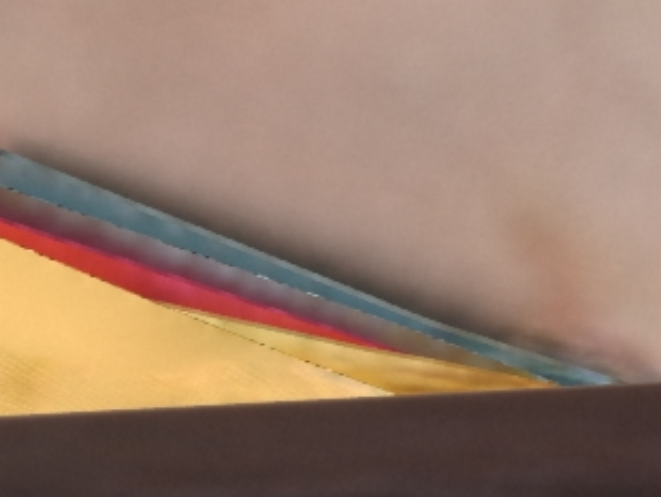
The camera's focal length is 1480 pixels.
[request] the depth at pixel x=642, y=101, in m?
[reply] 0.230
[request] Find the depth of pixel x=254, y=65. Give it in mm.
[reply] 221
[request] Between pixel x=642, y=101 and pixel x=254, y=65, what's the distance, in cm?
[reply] 6.1
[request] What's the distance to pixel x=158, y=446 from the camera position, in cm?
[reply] 9.6
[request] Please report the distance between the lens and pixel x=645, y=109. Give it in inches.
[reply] 9.1
